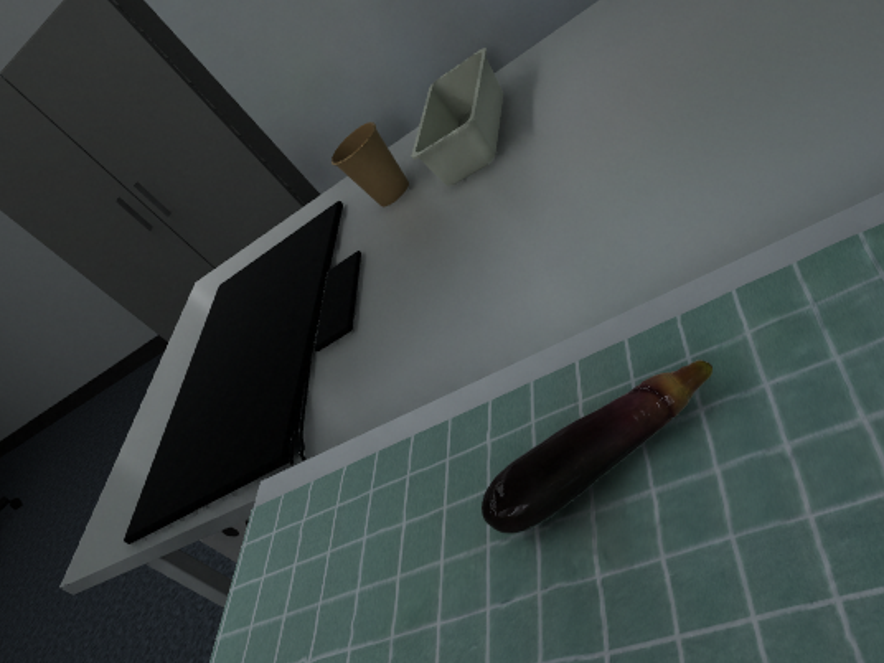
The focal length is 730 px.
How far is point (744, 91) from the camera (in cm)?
66.6
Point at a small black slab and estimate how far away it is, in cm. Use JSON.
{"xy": [329, 324], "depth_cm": 90.4}
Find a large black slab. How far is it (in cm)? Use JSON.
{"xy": [223, 424], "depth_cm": 91.4}
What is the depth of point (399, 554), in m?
0.549
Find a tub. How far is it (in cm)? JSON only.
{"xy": [460, 112], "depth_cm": 103.4}
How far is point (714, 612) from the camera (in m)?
0.375
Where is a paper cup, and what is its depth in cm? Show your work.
Location: (362, 159)
Edge pixels: (346, 137), (404, 194)
Apparent size = sqrt((404 - 346)^2 + (194 - 137)^2) = 81 px
Physical size ≈ 11.3 cm
Depth = focal length * physical size / apparent size = 730 * 11.3 / 81 = 101.8 cm
